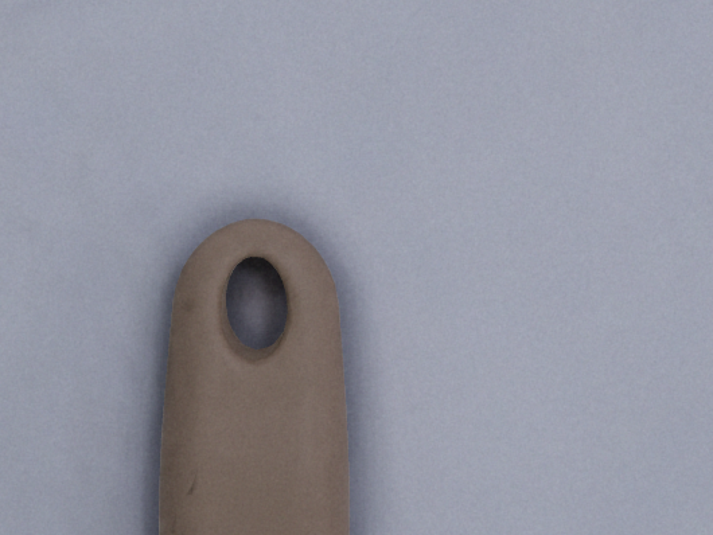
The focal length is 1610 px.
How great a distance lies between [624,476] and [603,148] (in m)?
0.041

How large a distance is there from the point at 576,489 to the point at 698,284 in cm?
2.9

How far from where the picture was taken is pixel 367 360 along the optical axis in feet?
0.636

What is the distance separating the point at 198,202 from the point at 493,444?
1.81 inches

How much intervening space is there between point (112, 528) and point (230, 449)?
0.087ft

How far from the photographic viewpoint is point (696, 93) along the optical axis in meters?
0.186

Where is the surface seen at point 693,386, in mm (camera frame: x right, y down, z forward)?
(41, 14, 193)

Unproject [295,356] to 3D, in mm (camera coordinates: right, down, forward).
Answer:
(-7, 10, 182)

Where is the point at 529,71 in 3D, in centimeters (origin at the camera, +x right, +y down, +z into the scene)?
(2.0, -2.2, 18.6)

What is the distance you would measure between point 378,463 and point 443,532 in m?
0.012

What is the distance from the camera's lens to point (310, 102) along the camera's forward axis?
187mm

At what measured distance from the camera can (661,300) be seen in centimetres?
19.1

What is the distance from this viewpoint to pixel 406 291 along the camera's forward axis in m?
0.192

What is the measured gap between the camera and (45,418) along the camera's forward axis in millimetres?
197

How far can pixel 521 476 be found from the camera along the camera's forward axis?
0.196 meters

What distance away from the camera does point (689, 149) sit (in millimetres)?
187

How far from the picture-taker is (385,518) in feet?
0.650
